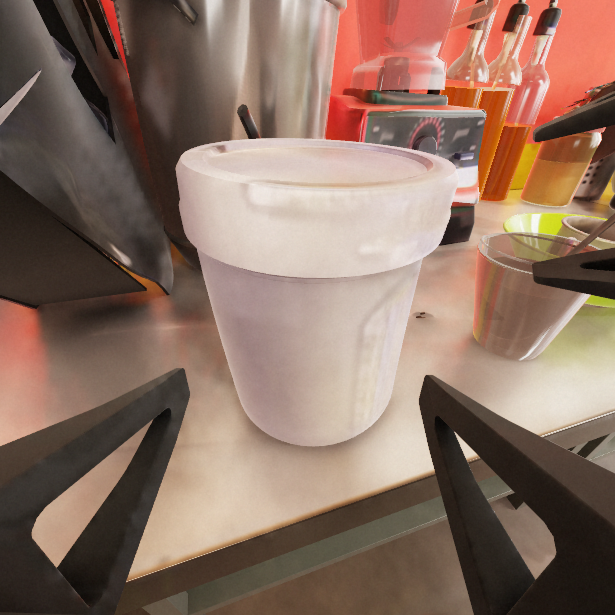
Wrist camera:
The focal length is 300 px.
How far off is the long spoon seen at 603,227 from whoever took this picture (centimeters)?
Its depth is about 20.9 cm.

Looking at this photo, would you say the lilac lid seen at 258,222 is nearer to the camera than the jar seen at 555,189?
yes

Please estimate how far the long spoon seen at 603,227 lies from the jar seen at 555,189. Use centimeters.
About 47.3 cm apart.

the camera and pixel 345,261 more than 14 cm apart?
no

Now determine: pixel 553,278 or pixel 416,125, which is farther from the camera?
pixel 416,125

